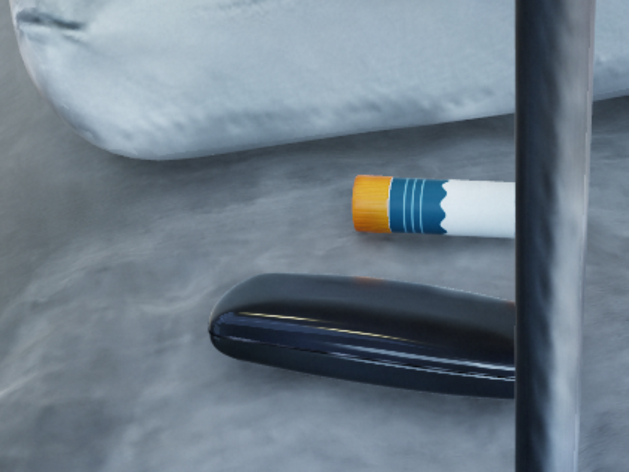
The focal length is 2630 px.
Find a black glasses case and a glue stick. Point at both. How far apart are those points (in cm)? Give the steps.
Black glasses case: pixel (420, 356), depth ~ 113.7 cm
Glue stick: pixel (459, 205), depth ~ 124.4 cm
Difference in the image plane ~ 7.5 cm
Depth difference = 124.4 - 113.7 = 10.7 cm
Straight-line distance = sqrt(difference in the image plane**2 + depth difference**2) = sqrt(7.5**2 + 10.7**2) = 13.1 cm
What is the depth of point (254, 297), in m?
1.176
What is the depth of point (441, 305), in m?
1.163
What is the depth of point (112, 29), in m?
1.305
